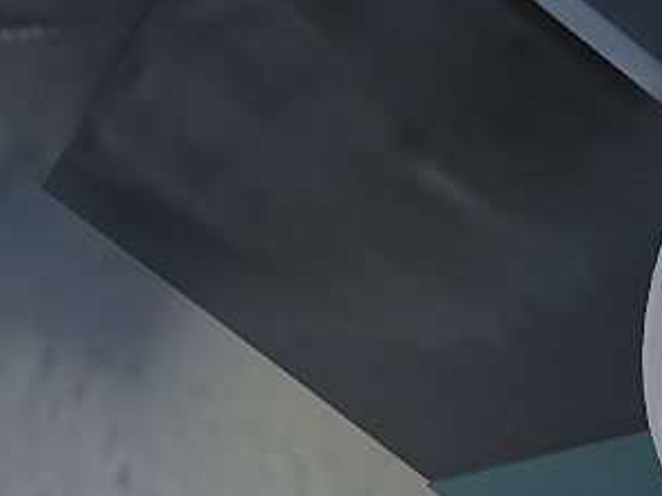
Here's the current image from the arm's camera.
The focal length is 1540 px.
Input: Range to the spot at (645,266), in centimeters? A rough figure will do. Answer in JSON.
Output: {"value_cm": 79}
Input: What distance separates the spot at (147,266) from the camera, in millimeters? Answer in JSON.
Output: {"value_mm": 1153}
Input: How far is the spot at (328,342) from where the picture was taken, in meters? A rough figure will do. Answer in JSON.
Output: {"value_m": 1.08}
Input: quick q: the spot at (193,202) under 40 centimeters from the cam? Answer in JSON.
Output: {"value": false}
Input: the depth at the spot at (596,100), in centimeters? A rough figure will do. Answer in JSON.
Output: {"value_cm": 70}
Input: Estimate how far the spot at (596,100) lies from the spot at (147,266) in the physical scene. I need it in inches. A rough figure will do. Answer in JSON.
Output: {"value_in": 21}
